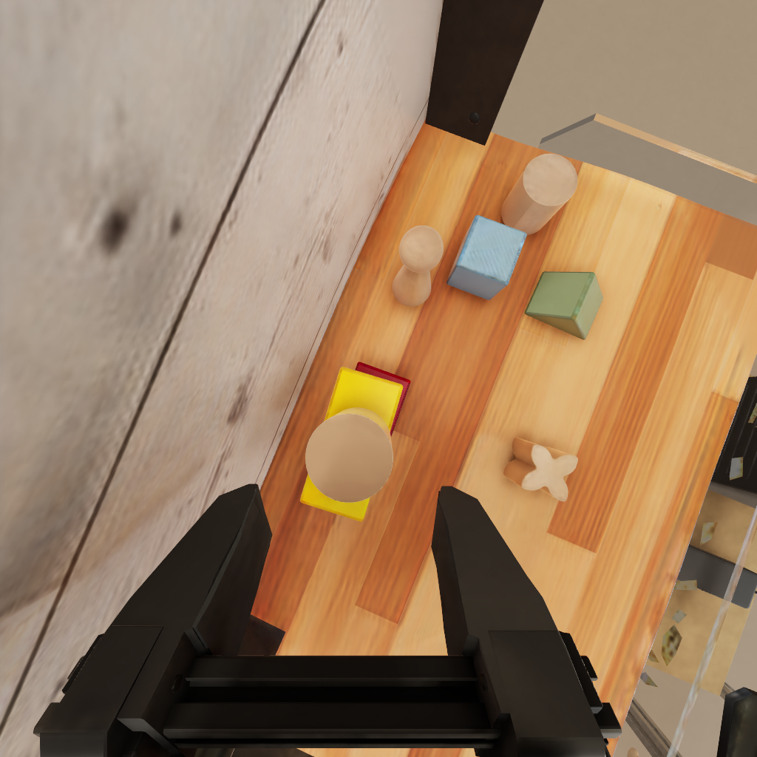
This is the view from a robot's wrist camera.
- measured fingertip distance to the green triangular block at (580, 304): 16 cm.
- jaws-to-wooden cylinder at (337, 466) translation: 0 cm left, 1 cm up, 1 cm forward.
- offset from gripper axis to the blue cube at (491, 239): 7 cm right, 7 cm up.
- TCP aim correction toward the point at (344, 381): 1 cm left, 2 cm up.
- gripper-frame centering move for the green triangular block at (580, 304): 12 cm right, 4 cm up.
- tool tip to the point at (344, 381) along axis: 5 cm.
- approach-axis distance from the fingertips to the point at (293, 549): 5 cm.
